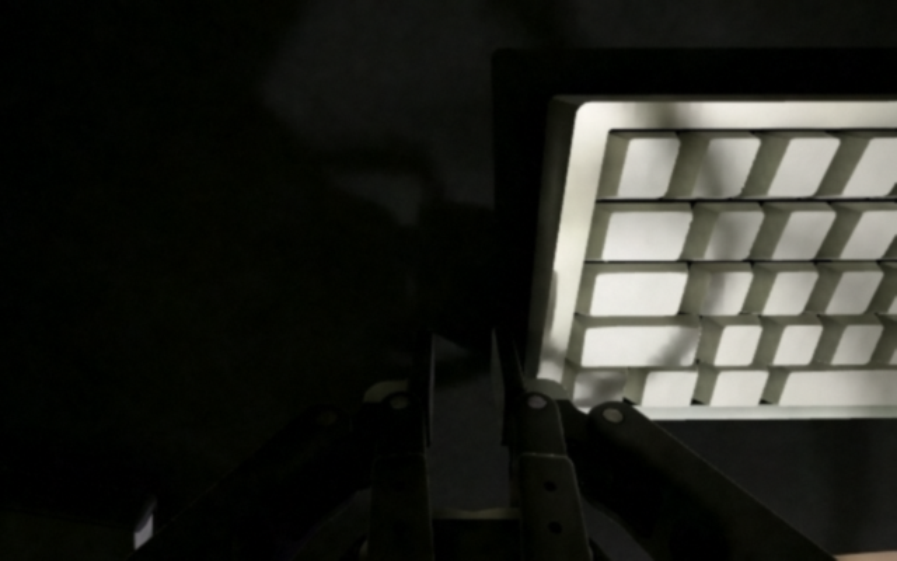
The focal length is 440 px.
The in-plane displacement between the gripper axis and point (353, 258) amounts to 3.9 cm to the left and 3.4 cm up.
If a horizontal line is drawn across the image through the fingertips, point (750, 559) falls below it.
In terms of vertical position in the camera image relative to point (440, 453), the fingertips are further up.
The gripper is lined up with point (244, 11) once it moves 6.2 cm to the left and 10.9 cm up.
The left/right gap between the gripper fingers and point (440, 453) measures 0.9 cm to the left.
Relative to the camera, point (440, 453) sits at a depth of 19.6 cm.
